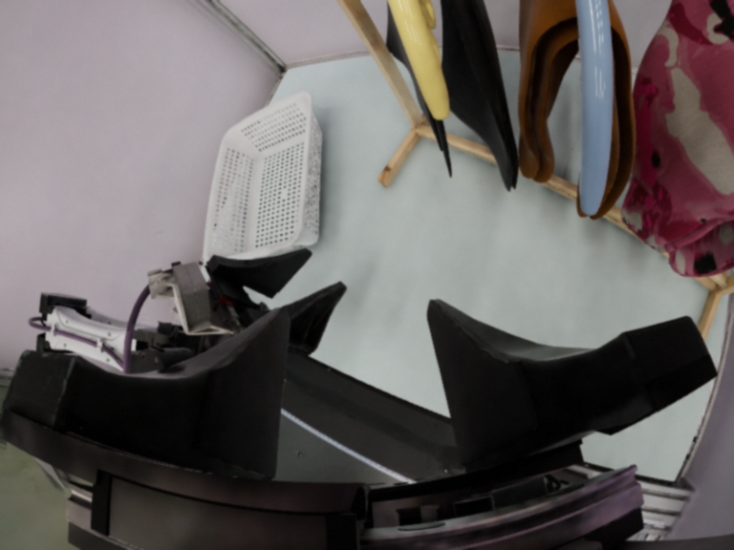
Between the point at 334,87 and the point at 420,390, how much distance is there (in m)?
0.701

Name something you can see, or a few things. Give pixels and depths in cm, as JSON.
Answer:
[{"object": "black trousers", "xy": [464, 65], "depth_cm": 33.5}, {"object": "white plastic basket", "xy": [251, 223], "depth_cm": 69.8}, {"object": "wooden clothes rack", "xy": [377, 49], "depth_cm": 35.7}, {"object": "yellow hanger", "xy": [427, 52], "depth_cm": 10.4}, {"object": "blue hanger", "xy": [597, 168], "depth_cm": 9.2}, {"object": "brown trousers", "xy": [551, 46], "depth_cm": 10.3}]

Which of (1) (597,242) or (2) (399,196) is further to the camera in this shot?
(2) (399,196)

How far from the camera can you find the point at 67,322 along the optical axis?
0.977 feet

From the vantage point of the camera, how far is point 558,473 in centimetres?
33.9

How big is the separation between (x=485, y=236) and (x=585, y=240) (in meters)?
0.161

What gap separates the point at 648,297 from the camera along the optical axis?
0.340m

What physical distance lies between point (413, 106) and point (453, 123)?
3.83 inches

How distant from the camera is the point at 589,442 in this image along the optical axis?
13.35 inches

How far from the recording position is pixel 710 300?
0.901ft

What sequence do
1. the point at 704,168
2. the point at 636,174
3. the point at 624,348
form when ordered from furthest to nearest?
the point at 636,174 → the point at 704,168 → the point at 624,348

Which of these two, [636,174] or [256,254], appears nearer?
[636,174]

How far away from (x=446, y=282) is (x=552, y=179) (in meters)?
0.231

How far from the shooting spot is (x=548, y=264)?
42.2 cm

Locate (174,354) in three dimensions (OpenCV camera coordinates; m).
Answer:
(-0.185, 0.077, 0.261)

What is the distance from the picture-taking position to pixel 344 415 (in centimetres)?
51.4

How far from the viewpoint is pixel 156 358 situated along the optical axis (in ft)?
0.787

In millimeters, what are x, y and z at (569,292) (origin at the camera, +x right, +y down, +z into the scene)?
(296, 26, 401)
